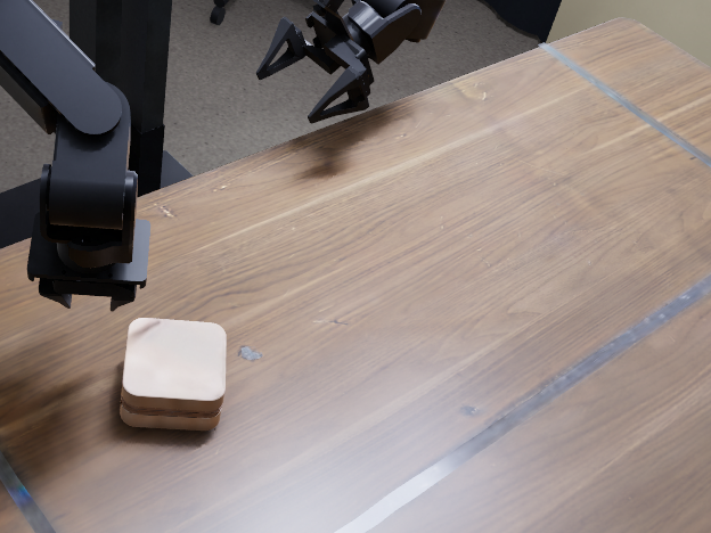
Q1. Give me the direct distance from the surface at (129, 91) to the pale pink box at (184, 383).
A1. About 85.3 centimetres

Q2. Distance of the surface at (95, 8) from the lens?
A2. About 143.2 centimetres

Q3. Report the depth value at the pale pink box at (184, 383).
A3. About 92.8 centimetres

Q4. When you look at this photo, can you tell me which of the two, the surface at (13, 43) or the surface at (329, 368), is positioned farther away from the camera that took it?
A4. The surface at (329, 368)

Q5. Estimate the distance between the camera and the surface at (2, 344).
A5. About 97.6 centimetres

